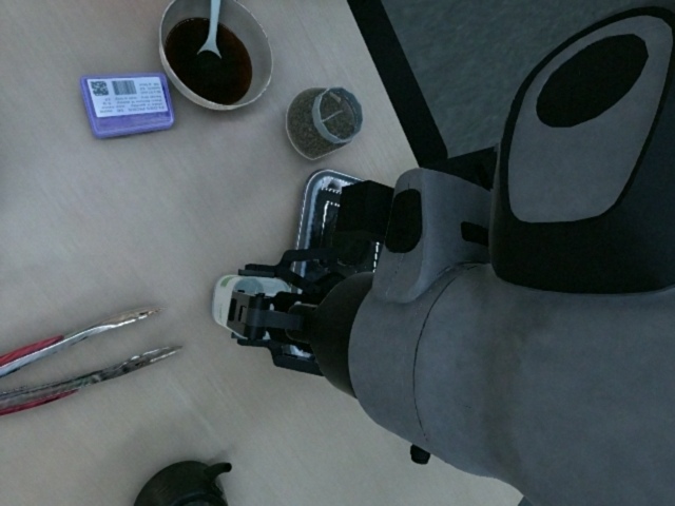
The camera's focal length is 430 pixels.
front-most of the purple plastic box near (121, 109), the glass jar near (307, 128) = The purple plastic box.
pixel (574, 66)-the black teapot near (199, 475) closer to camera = Pixel (574, 66).
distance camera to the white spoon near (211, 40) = 0.46 metres.
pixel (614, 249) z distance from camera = 0.11 metres.
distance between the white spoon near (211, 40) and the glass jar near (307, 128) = 0.14 metres.
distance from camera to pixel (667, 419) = 0.10 metres.
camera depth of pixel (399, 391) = 0.17 metres.
